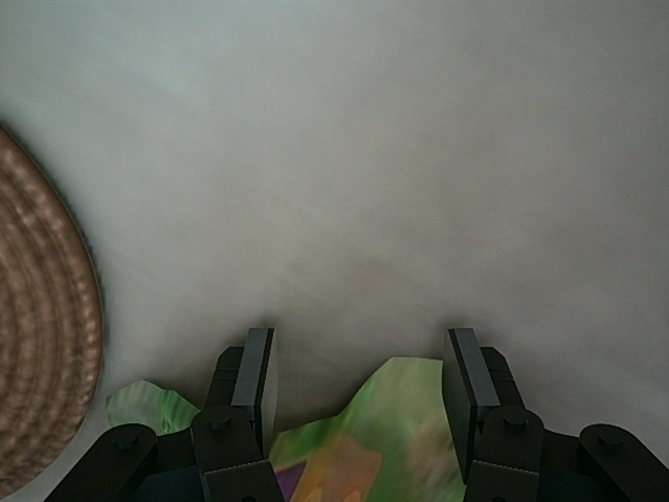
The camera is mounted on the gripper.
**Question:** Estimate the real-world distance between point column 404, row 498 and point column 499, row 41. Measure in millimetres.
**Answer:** Around 124 millimetres.

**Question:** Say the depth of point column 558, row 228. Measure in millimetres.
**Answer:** Around 195 millimetres.

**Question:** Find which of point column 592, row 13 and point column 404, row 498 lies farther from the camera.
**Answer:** Point column 404, row 498.

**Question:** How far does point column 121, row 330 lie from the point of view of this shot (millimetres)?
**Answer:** Around 211 millimetres.

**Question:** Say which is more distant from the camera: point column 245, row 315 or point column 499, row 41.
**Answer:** Point column 245, row 315.

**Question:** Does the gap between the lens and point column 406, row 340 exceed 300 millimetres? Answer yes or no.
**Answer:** No.

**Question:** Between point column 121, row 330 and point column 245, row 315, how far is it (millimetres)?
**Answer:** Around 35 millimetres.

